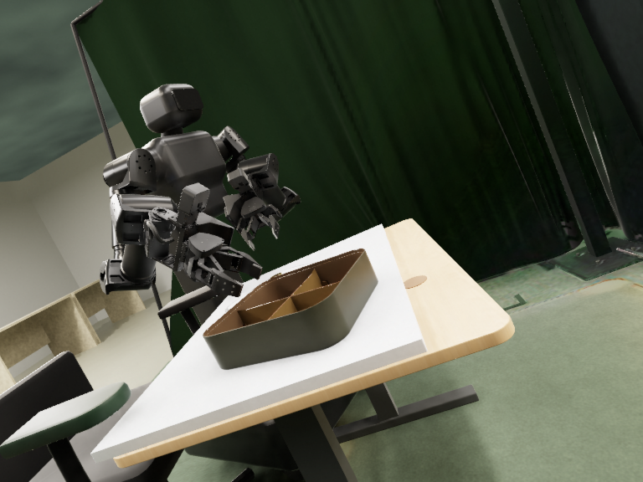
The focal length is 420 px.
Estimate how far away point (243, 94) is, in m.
2.146
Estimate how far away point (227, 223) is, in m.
2.336
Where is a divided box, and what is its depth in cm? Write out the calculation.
Location: (302, 306)
Opposite edges: (207, 344), (375, 286)
Apparent size = sqrt((375 - 207)^2 + (344 - 286)^2) = 178 px
Physical size ≈ 29.7 cm
Distance = focal length * physical size / apparent size = 420 * 29.7 / 178 = 70.1 cm
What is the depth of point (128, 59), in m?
2.248
